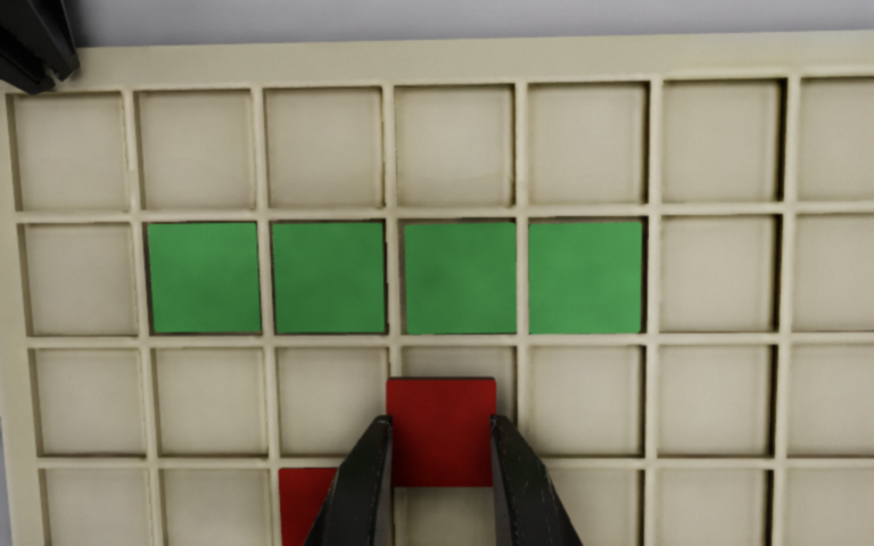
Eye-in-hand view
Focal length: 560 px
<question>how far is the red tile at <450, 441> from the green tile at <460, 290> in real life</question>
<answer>3.4 cm</answer>
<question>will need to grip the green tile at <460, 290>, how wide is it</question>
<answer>2.5 cm</answer>
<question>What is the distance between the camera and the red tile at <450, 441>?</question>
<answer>12.6 cm</answer>
